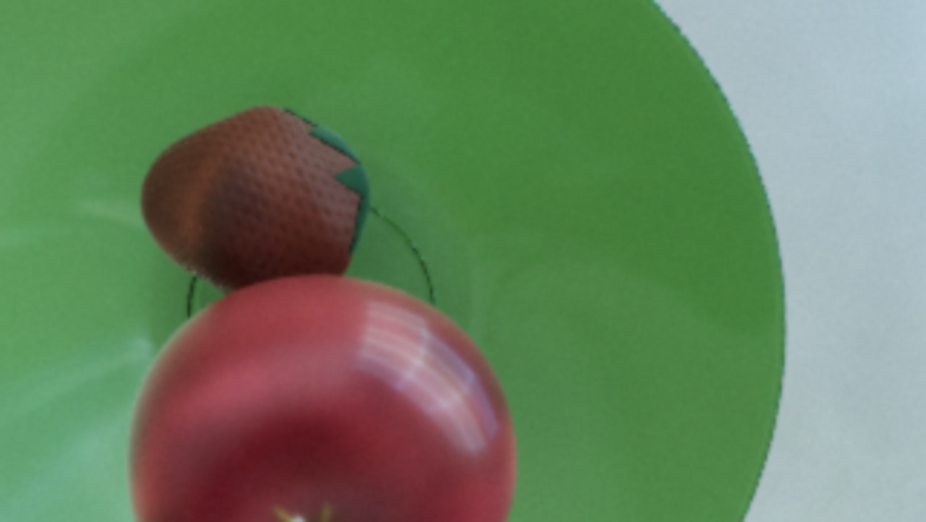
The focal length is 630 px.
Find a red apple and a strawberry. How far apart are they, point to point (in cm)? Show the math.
Red apple: pixel (356, 465), depth ≈ 8.8 cm
Strawberry: pixel (312, 200), depth ≈ 11.7 cm
Offset in the image plane ≈ 4.6 cm
Depth offset = 11.7 - 8.8 = 2.9 cm
Distance = √(offset in the image plane² + depth offset²) = √(4.6² + 2.9²) = 5.4 cm
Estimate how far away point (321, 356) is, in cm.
8.8
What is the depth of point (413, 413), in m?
0.089
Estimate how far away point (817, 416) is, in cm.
18.6
